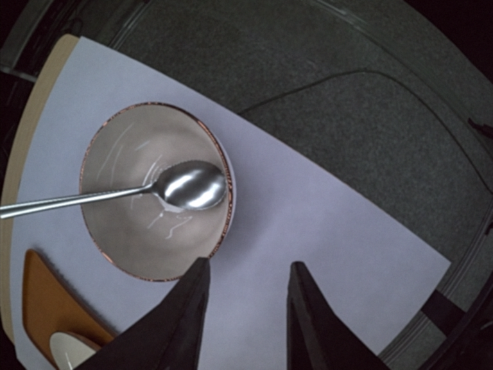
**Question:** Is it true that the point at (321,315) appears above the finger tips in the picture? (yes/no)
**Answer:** No

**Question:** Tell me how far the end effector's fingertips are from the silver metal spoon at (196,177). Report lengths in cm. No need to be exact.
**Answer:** 9

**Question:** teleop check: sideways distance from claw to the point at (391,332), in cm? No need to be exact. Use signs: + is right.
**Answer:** 15

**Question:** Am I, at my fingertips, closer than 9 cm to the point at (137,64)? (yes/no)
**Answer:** No

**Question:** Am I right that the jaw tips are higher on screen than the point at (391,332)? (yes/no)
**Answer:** Yes

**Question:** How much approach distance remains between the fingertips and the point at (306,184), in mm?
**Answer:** 93

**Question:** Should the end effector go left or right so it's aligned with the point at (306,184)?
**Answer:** right

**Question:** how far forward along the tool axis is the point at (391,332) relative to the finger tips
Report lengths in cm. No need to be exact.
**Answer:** 1

